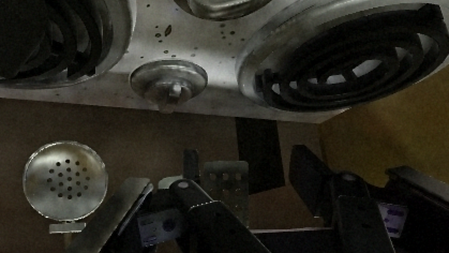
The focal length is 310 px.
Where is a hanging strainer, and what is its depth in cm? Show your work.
Position in the image: (30, 180)
Endpoints: (32, 154), (93, 211)
Apparent size = sqrt((93 - 32)**2 + (211 - 154)**2) = 83 px
Real size ~ 4.4 cm
Depth = focal length * real size / apparent size = 310 * 4.4 / 83 = 16.4 cm
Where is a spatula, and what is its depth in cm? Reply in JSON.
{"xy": [234, 166], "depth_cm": 19.3}
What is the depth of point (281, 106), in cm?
22.9
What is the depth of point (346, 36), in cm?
15.3
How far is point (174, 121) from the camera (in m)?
0.27
